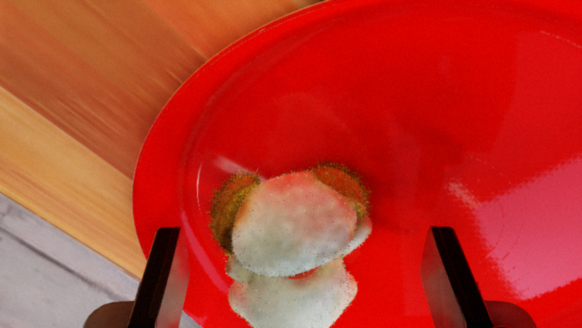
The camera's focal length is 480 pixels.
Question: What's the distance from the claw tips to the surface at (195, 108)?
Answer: 5.2 cm

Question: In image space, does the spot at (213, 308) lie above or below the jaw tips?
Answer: below

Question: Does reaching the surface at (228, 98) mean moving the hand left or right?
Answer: left

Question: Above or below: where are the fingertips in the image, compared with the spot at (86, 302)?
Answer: above

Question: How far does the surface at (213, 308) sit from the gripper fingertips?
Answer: 6.6 cm

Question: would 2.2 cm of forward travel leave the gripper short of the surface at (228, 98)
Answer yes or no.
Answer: no

